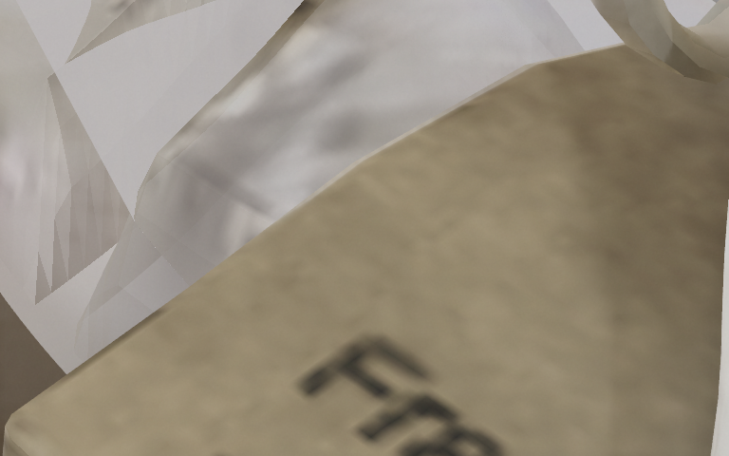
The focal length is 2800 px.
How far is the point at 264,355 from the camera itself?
42.1cm

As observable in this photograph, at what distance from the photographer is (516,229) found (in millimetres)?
441

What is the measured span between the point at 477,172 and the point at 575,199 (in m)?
0.02

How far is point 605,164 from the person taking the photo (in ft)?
1.48

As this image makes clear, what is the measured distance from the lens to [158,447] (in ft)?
1.34

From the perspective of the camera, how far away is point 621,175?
451 mm

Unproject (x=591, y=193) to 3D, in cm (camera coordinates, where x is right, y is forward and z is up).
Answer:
(3.6, 44.8, 0.6)

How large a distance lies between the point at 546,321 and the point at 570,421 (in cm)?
1.9

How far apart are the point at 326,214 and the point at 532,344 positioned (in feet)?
0.13

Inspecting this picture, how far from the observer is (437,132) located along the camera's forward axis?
17.82 inches

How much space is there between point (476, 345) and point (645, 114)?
5.9cm

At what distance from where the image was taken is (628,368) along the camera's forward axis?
426 mm

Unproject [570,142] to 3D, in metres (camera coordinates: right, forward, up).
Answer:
(0.033, 0.454, 0.014)

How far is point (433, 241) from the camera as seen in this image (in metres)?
0.44

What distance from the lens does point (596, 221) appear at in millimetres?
444

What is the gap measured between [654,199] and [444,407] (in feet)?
0.18

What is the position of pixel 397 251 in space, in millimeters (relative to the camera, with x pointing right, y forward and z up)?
(5, 436, -4)

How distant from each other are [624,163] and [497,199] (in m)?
0.02
